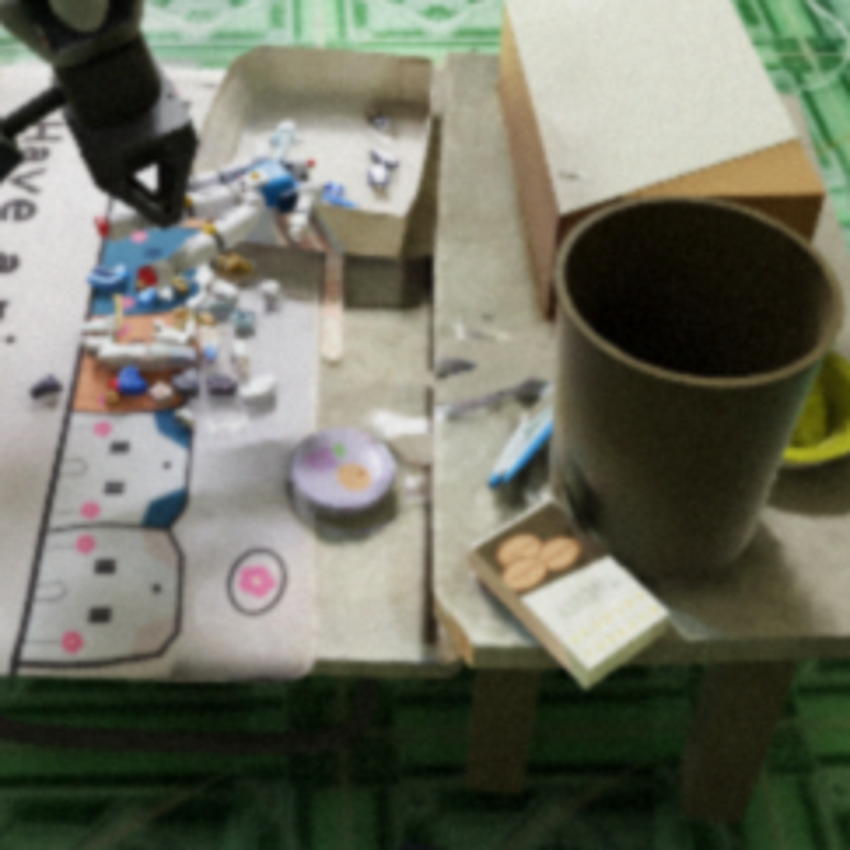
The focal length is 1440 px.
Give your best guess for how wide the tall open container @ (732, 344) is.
roughly 133 mm

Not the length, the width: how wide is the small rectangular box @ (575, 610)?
roughly 62 mm

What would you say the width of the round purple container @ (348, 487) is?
roughly 67 mm

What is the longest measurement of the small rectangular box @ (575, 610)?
roughly 100 mm

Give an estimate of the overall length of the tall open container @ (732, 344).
roughly 212 mm

